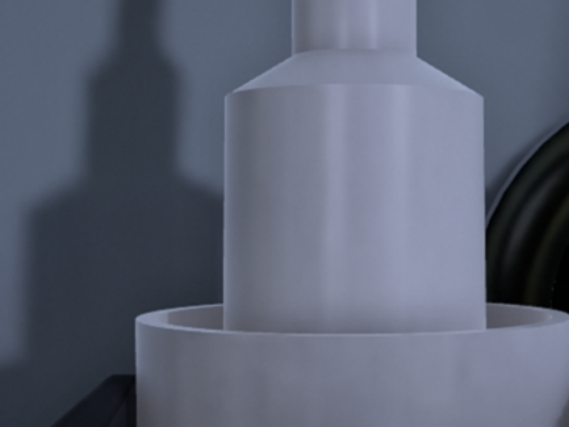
[INFO] lens-to-white pump @ (317, 375) distance: 0.090 m
[INFO] camera-to-spot at pixel (288, 170) distance: 0.100 m
[INFO] far object the spot at pixel (13, 16) vs the spot at pixel (358, 355): the spot at pixel (13, 16)
[INFO] depth to the spot at pixel (406, 133): 0.099 m
[INFO] viewer distance to the spot at pixel (490, 347): 0.092 m
